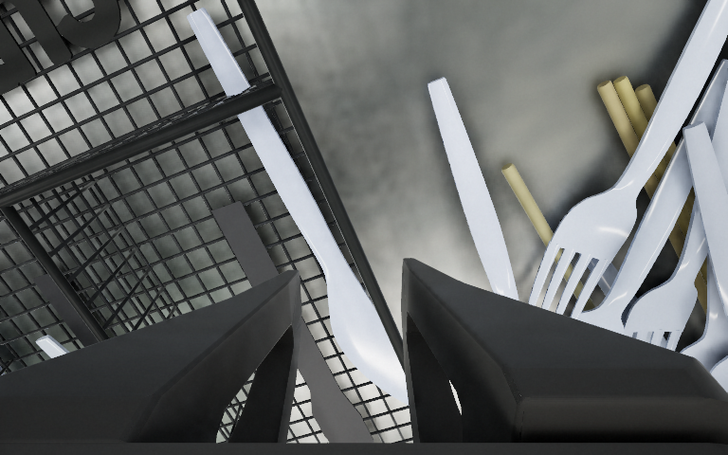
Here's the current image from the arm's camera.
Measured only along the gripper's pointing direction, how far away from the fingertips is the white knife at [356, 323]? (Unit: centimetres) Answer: Approx. 6.4 cm.
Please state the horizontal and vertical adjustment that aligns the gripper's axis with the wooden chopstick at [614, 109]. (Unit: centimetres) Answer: Right 8.6 cm, up 2.9 cm.
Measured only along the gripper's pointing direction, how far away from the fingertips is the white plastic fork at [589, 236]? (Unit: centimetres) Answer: Approx. 6.3 cm.
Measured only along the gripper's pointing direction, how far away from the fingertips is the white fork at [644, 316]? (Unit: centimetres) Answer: Approx. 6.2 cm.
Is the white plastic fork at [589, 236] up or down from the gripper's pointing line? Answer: Down.
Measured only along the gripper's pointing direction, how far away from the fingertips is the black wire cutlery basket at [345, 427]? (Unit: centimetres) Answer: Approx. 6.7 cm.
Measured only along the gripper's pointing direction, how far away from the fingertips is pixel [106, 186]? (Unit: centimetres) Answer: Approx. 7.5 cm.
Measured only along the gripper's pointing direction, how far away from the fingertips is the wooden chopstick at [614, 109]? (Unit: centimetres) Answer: Approx. 6.4 cm.
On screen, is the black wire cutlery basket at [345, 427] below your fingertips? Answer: Yes.
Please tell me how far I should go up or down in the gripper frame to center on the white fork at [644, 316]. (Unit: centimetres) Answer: Down 5.2 cm.
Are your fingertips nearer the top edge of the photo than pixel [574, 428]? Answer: Yes.
